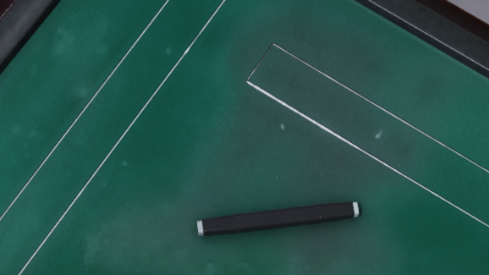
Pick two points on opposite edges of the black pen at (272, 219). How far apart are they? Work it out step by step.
Real size ≈ 7.4 cm
Edges: (238, 223), (318, 214)
Size in the image = √((318 − 238)² + (223 − 214)²) = 81 px
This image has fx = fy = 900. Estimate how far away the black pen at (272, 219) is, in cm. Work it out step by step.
Distance from the camera = focal length × real size ÷ size in the image = 900 × 7.4 ÷ 81 = 82.2 cm
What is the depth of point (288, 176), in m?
0.851
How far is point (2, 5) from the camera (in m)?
0.888
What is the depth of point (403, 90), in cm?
88.3
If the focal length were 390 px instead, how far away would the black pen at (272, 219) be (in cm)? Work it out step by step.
Distance from the camera = focal length × real size ÷ size in the image = 390 × 7.4 ÷ 81 = 35.6 cm
